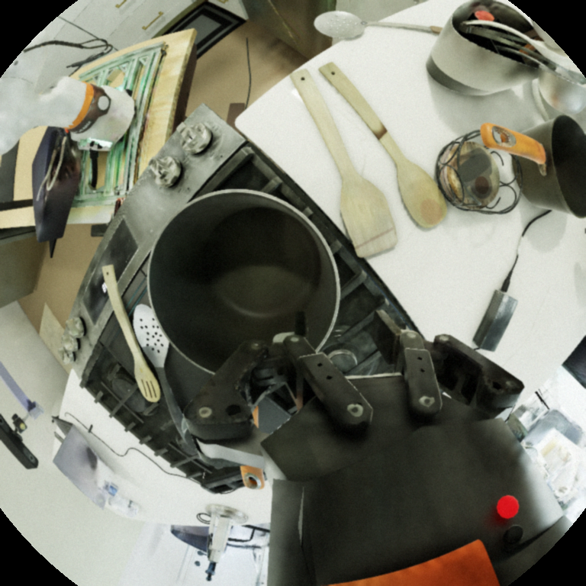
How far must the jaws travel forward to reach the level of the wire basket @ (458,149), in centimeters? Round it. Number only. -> 11
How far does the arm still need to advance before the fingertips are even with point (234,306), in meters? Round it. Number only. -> 0.18
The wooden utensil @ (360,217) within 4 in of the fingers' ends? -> Nope
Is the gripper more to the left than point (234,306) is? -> Nope
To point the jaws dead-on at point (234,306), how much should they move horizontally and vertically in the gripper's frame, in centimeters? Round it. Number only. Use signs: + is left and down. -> 12, 6
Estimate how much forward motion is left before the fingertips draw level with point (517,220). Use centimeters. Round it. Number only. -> 18
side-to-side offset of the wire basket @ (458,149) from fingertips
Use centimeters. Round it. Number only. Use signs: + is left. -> -17
